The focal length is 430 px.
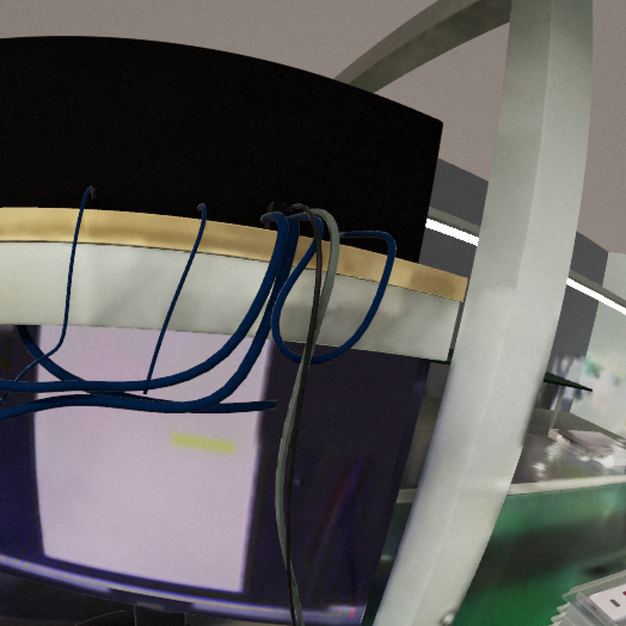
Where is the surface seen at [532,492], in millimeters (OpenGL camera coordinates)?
(619, -472, -1019)

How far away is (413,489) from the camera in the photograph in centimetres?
93.3

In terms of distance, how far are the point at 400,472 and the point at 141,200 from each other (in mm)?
269

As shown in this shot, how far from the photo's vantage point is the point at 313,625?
0.32 metres

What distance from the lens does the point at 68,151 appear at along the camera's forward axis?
21.3 cm

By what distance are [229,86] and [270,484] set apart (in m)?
0.28

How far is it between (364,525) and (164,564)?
175mm

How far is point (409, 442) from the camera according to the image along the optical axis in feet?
1.04

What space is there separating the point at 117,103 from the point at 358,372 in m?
0.24

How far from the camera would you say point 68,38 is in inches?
7.90

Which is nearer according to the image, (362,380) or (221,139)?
(221,139)

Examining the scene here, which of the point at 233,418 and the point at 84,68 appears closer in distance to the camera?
the point at 84,68

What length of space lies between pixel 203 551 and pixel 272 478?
8.9cm

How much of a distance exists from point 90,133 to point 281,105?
0.370ft

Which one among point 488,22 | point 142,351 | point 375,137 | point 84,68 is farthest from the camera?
point 488,22

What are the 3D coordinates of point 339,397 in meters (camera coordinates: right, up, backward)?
(0.020, -0.061, -0.311)

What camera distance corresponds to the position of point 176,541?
0.30 m

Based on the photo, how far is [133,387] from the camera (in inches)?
8.19

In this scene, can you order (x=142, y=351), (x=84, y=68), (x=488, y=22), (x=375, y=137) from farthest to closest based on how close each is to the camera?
(x=488, y=22) → (x=142, y=351) → (x=375, y=137) → (x=84, y=68)

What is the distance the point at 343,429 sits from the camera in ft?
1.02

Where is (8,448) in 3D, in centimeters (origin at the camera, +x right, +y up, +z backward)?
(-25.7, -9.5, -28.7)

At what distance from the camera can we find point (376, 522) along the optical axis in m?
0.32

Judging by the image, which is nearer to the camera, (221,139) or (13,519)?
(221,139)
